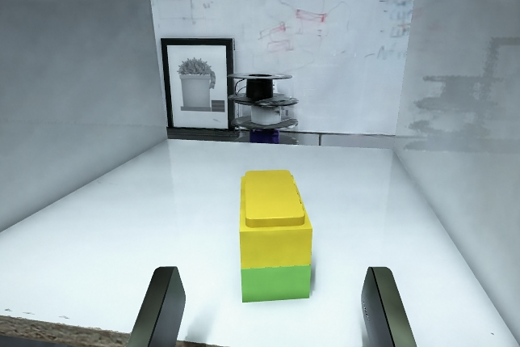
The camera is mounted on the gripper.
1. need to line the fingers up with the spot at pixel <383, 179>, which way, left or right? Tell me briefly.
Right, as far as I can tell.
2. Quick one: is the spot at pixel <517, 90> leftward of the tool tip? (Y/N)
N.
3. Ignoring left-right and up-down, how far ahead of the fingers along the gripper's axis is the toy block seen at <279, 239>? Roughly is fine. Tell me briefly.
Still 2 centimeters.
4. how far ahead of the gripper tips is the spot at pixel <383, 179> along its axis
Roughly is fine. Tell me briefly.
Roughly 16 centimeters ahead of the tips.
